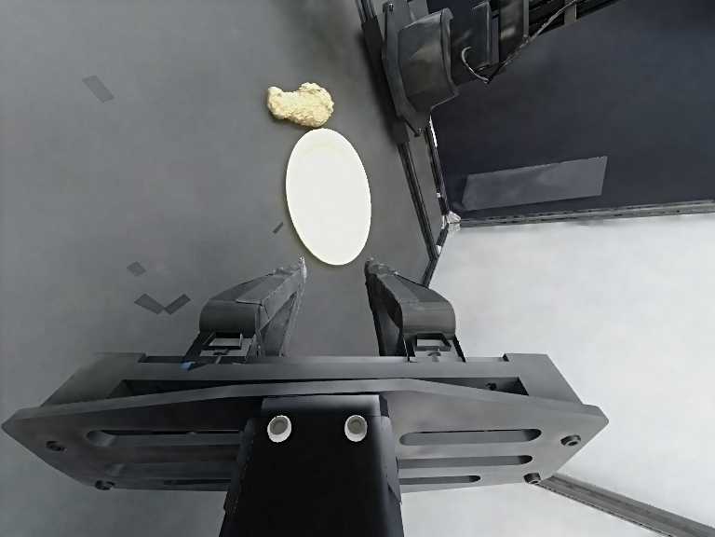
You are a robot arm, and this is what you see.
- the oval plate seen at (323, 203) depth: 36.2 cm
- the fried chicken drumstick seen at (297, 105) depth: 29.3 cm
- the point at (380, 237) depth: 49.6 cm
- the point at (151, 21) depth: 20.1 cm
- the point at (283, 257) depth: 30.9 cm
